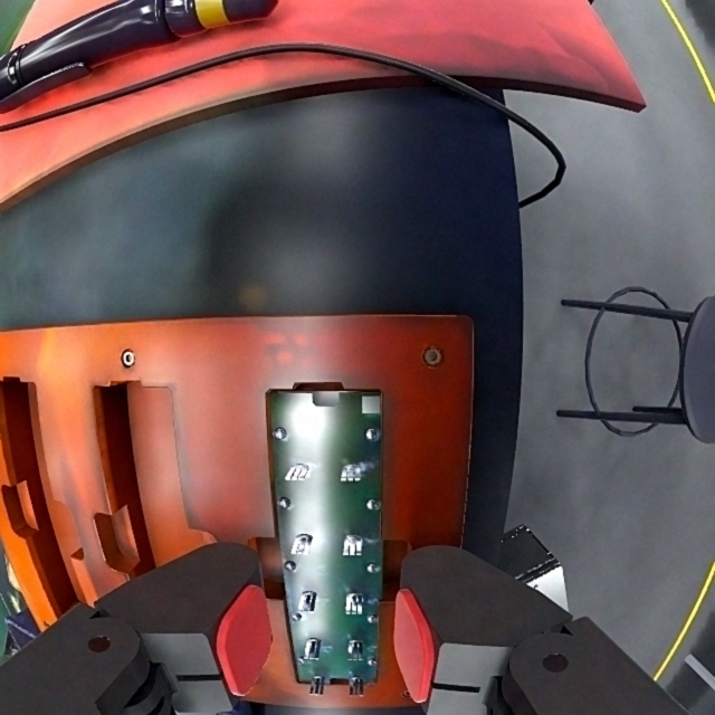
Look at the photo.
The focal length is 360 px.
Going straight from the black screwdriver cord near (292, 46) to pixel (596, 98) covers 0.18 meters.
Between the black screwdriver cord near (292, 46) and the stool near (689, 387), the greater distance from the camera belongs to the stool.
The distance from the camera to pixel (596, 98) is 0.15 meters.
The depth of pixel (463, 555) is 0.10 meters.
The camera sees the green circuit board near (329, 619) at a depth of 0.14 meters.
